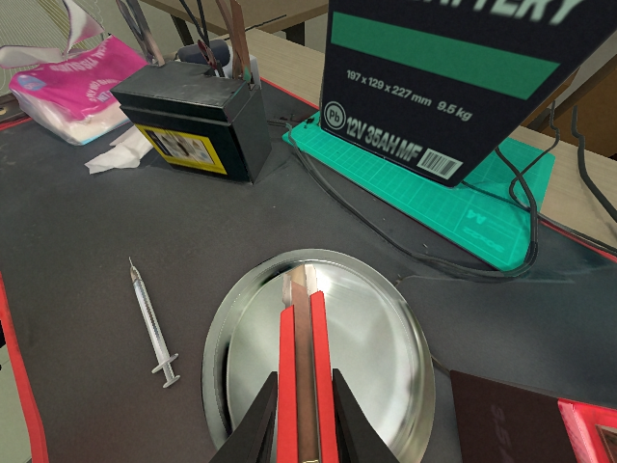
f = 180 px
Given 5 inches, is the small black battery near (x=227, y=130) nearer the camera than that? No
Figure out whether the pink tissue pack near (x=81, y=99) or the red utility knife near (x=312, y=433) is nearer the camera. The red utility knife
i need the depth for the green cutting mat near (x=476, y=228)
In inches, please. 7 inches
